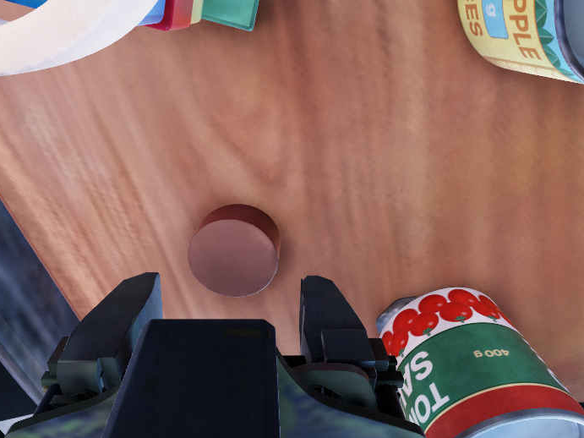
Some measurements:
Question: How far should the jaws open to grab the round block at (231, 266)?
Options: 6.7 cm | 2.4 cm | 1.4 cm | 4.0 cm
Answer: 4.0 cm

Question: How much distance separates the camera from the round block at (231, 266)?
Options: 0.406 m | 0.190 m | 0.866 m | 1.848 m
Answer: 0.190 m

